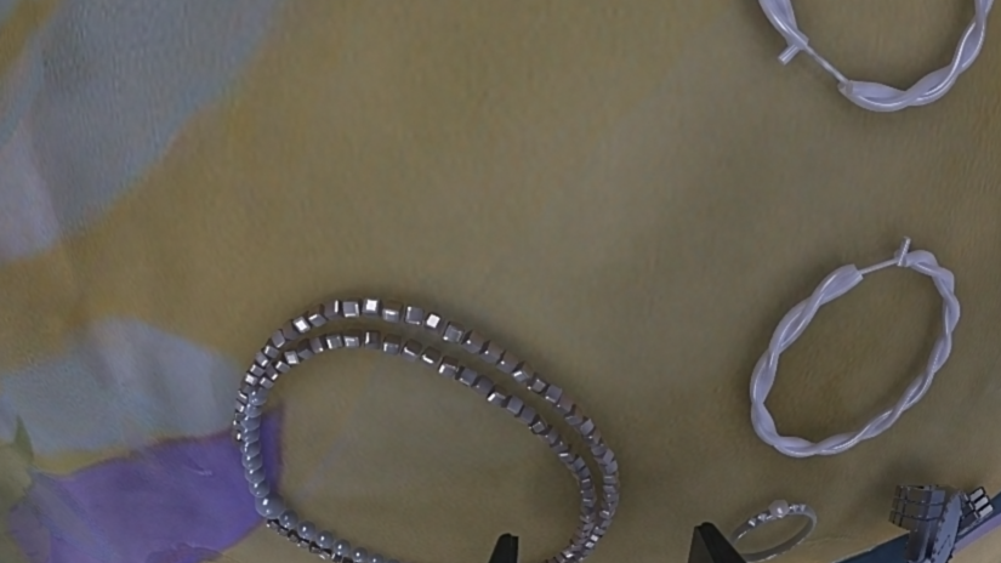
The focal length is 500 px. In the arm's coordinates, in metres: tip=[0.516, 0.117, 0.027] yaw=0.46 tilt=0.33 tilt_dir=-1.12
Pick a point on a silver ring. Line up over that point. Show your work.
Silver ring: pixel (798, 509)
Going straight down, the gripper lands at: (601, 511)
Offset right in the image ≈ 0.039 m
Offset up in the image ≈ -0.004 m
Image right, in the arm's axes = (cos(yaw), sin(yaw)) = (cos(0.46), sin(0.46)) = (0.896, 0.444)
Image up, in the arm's axes = (-sin(yaw), cos(yaw)) = (-0.444, 0.896)
Move = offset right × image right + offset up × image up = 0.039 × (0.896, 0.444) + (-0.004) × (-0.444, 0.896) = (0.037, 0.014) m
Target = tip + move = (0.516, 0.117) + (0.037, 0.014) = (0.553, 0.131) m
Distance to move = √(0.037² + 0.014²) = 0.040 m
Lined up already (within 0.02 m)? 0.040 ≥ 0.02, so no
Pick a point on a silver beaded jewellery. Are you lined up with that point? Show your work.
Silver beaded jewellery: pixel (273, 505)
Going straight down, the gripper lands at: (601, 511)
Offset right in the image ≈ -0.061 m
Offset up in the image ≈ -0.001 m
Image right, in the arm's axes = (cos(yaw), sin(yaw)) = (cos(0.46), sin(0.46)) = (0.896, 0.444)
Image up, in the arm's axes = (-sin(yaw), cos(yaw)) = (-0.444, 0.896)
Move = offset right × image right + offset up × image up = -0.061 × (0.896, 0.444) + (-0.001) × (-0.444, 0.896) = (-0.054, -0.028) m
Target = tip + move = (0.516, 0.117) + (-0.054, -0.028) = (0.462, 0.089) m
Distance to move = √((-0.054)² + (-0.028)²) = 0.061 m
Lined up (within 0.02 m)? 0.061 ≥ 0.02, so no
